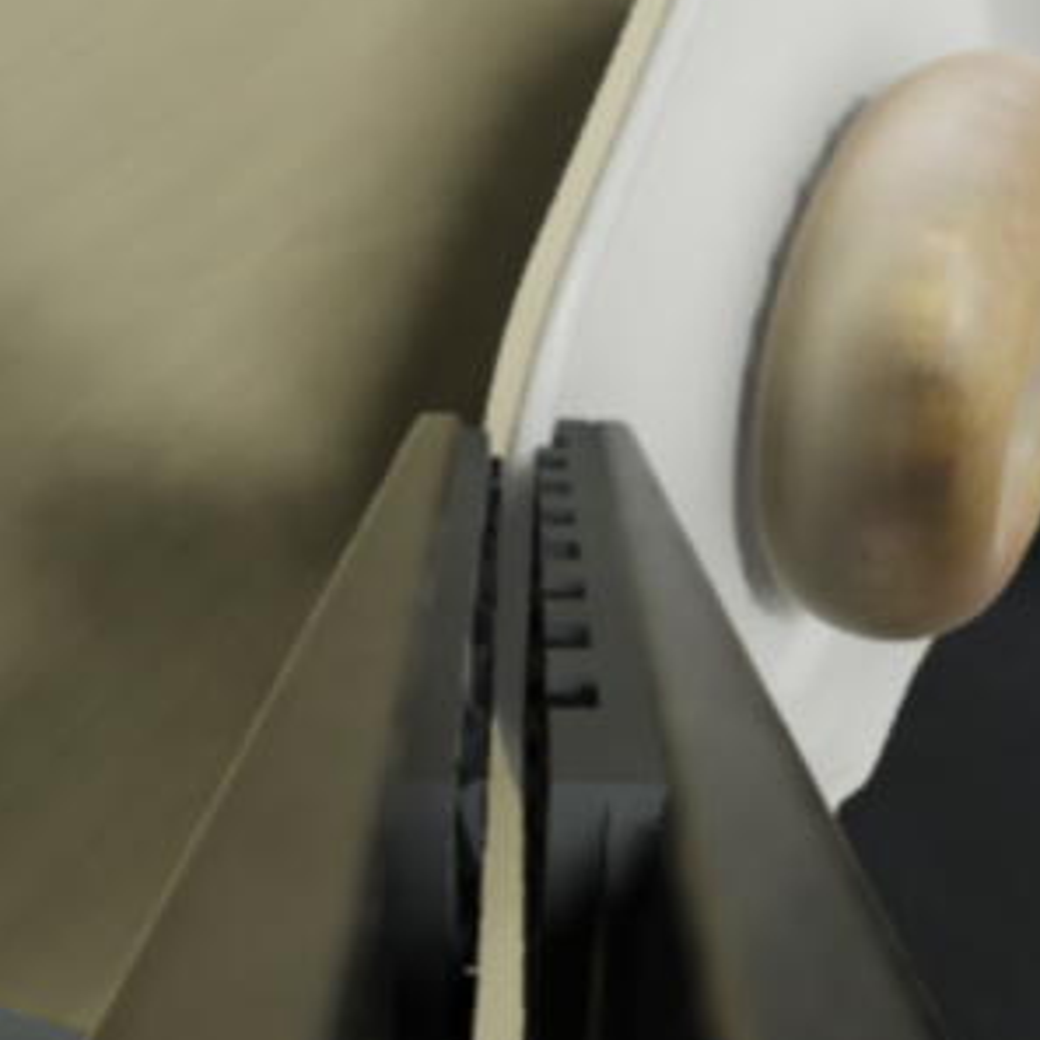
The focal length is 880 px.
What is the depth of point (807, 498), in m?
0.10
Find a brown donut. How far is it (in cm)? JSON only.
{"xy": [936, 512], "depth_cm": 9.9}
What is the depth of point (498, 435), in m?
0.07
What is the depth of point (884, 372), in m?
0.09
